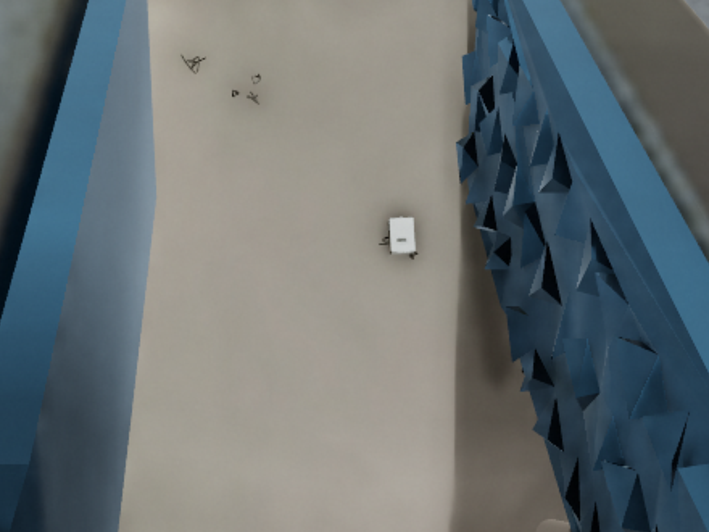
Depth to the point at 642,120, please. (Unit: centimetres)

Looks like 6.2 cm.

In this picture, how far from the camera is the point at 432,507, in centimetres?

The camera is 103.5 cm from the point at 432,507.

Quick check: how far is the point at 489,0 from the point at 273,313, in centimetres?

They're about 96.9 cm apart.

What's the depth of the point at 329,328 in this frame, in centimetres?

Its depth is about 104.8 cm.

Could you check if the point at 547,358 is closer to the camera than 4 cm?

nope

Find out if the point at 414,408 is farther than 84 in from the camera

nope

